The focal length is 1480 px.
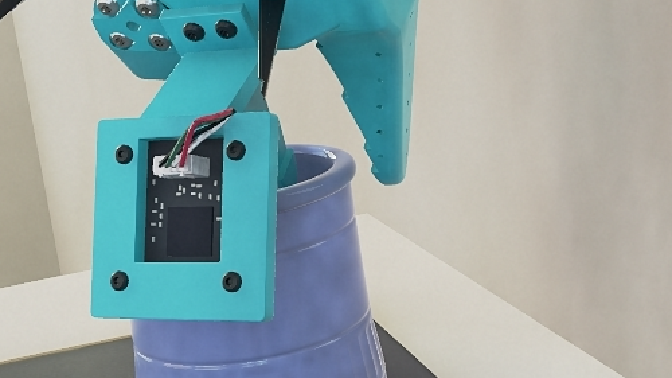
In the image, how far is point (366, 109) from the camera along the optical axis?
358 mm

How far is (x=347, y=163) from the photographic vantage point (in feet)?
1.272

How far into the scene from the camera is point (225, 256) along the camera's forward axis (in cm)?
30.4

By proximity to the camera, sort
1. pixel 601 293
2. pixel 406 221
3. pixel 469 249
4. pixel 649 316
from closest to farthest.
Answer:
pixel 649 316, pixel 601 293, pixel 469 249, pixel 406 221

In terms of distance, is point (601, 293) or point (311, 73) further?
point (311, 73)

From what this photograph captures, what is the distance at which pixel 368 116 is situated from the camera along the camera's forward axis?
0.360 metres

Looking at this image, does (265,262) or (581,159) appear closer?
(265,262)

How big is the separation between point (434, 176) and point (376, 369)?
0.157 meters

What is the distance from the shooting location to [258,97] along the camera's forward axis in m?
0.384

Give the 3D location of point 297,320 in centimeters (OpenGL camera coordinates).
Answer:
(-1.0, -3.3, -37.4)

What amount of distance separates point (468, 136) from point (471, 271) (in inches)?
2.08

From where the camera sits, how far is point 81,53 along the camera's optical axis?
60.09 inches

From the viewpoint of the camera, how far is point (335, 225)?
1.247ft

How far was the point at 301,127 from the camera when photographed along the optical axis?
715 millimetres

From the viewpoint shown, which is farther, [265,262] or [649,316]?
[649,316]

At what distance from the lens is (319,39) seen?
0.336m

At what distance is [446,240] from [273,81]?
9.15 inches

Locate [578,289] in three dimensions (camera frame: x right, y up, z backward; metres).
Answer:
(0.072, -0.030, -0.438)

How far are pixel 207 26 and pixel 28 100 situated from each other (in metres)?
2.056

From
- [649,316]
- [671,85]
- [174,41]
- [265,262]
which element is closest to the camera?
[265,262]

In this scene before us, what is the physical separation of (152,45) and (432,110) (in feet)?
0.682

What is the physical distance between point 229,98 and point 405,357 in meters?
0.167

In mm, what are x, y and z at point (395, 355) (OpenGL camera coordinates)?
(19, -52, -459)
